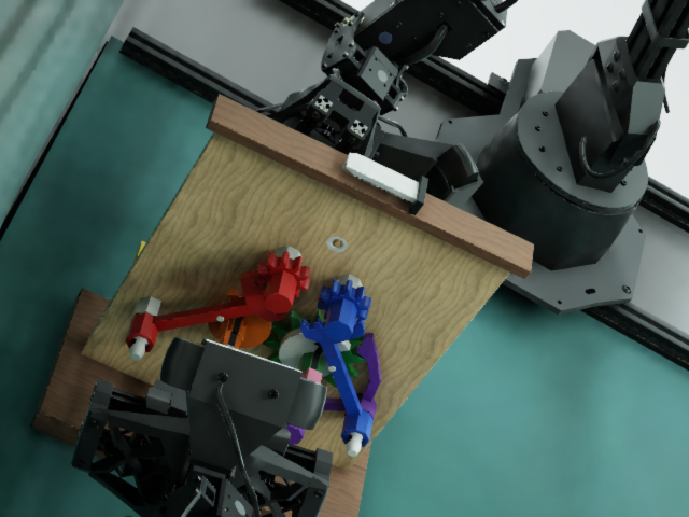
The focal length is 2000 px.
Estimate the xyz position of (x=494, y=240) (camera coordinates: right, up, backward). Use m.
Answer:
(0.095, 0.011, -1.260)

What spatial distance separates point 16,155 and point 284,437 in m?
0.276

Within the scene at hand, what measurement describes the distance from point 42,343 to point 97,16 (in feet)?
0.765

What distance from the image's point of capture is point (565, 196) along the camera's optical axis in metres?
1.596

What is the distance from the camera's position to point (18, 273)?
142.8 cm

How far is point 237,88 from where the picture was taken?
1632 millimetres

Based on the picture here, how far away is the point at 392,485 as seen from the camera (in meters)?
1.463

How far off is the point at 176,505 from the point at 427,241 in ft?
0.835

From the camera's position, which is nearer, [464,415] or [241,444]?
[241,444]

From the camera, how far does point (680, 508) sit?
158.7cm

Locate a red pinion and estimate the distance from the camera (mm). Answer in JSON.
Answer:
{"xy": [273, 275], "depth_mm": 1264}

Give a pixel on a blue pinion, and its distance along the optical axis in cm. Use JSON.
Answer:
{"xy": [336, 308], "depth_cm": 126.8}

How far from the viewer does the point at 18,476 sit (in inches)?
51.88

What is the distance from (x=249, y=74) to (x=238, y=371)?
623mm

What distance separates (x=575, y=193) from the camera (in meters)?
1.596

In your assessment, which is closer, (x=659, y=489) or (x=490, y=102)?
(x=659, y=489)

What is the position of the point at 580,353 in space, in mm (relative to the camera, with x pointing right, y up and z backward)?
(195, -79, -1649)

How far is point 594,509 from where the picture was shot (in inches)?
60.73

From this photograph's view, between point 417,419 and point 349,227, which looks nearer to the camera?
point 349,227
